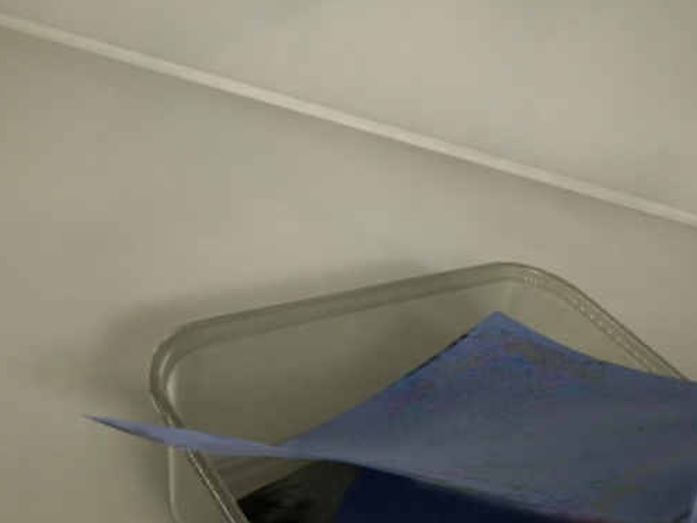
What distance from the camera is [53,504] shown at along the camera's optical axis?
23.4 centimetres

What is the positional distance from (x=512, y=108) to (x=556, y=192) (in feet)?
0.192

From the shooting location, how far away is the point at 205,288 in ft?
1.103

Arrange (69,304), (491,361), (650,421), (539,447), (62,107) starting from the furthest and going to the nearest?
(62,107)
(69,304)
(491,361)
(650,421)
(539,447)

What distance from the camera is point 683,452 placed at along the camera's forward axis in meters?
0.157

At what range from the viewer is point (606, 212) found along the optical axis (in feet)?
1.697

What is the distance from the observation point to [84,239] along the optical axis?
1.112 feet

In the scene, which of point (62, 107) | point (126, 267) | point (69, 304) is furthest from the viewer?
point (62, 107)

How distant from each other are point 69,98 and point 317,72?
14.5cm

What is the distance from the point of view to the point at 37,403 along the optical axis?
262 millimetres

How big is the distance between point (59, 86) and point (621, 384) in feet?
1.063

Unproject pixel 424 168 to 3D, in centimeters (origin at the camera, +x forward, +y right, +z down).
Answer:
(49.1, 4.4, -5.4)

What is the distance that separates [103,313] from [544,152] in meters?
0.315

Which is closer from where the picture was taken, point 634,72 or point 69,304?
point 69,304

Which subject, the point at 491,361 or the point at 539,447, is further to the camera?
the point at 491,361

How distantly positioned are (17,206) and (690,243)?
1.263 ft

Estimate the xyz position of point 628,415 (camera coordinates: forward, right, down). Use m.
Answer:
(0.216, 0.071, 0.039)

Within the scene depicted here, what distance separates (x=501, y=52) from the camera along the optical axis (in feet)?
1.605

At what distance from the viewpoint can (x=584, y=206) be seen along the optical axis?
20.24 inches

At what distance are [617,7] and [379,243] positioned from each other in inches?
7.91

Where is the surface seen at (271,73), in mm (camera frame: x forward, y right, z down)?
(499, -46, -112)

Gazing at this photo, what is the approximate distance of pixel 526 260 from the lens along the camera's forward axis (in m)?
0.436

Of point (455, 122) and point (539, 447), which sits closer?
point (539, 447)
